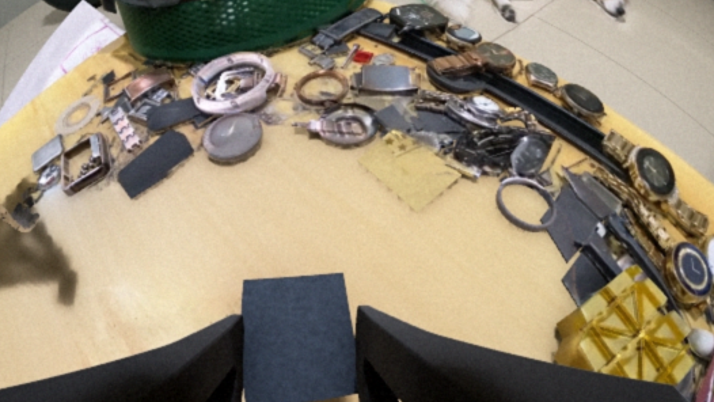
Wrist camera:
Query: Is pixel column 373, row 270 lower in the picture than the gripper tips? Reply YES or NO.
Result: NO.
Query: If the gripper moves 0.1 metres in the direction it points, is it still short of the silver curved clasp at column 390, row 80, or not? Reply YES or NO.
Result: YES
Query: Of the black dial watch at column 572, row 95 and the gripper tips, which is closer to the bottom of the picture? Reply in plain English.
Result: The gripper tips are closer to the bottom edge than the black dial watch at column 572, row 95.
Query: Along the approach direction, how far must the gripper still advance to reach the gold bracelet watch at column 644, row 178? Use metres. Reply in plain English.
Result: Depth-wise, along the approach, the gold bracelet watch at column 644, row 178 lies in front of the fingers by 0.072 metres.
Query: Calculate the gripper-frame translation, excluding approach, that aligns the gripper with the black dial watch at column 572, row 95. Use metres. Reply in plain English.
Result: Lining the jaws up with the black dial watch at column 572, row 95 requires a translation of 0.189 metres right and 0.073 metres up.
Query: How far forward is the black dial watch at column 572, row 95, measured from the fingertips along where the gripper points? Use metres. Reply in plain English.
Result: Counting only the direction the gripper points, the black dial watch at column 572, row 95 is ahead of the jaw tips by 0.140 metres.
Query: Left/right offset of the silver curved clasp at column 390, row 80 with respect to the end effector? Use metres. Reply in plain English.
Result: The arm's lateral step to align the jaws with the silver curved clasp at column 390, row 80 is 0.059 metres right.
